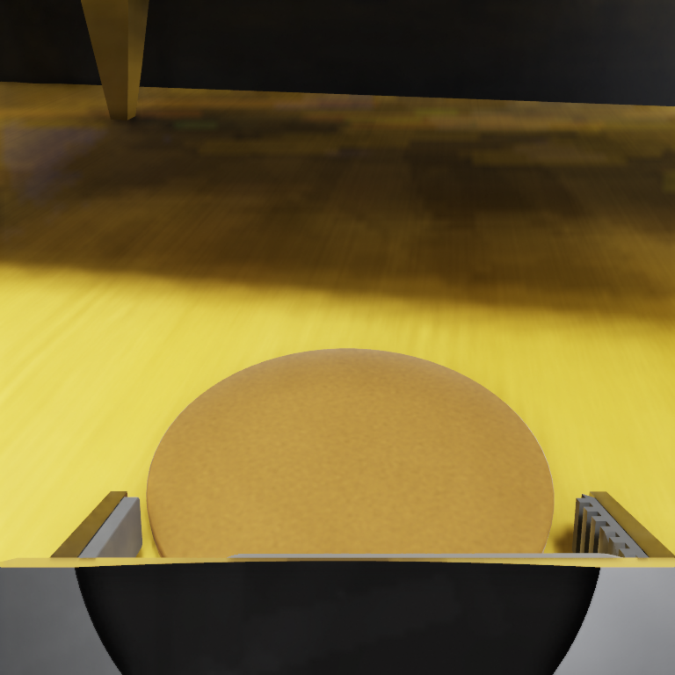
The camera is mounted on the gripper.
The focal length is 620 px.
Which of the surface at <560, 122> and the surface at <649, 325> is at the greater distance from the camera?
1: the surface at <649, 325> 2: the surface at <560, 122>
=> 2: the surface at <560, 122>
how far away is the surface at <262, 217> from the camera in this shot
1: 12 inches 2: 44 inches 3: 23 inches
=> 1: 12 inches
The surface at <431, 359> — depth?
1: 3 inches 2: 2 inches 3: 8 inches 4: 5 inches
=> 3: 8 inches
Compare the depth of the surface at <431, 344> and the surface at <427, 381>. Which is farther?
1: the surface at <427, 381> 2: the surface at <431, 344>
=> 2: the surface at <431, 344>
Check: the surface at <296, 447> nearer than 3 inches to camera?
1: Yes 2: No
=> 2: No
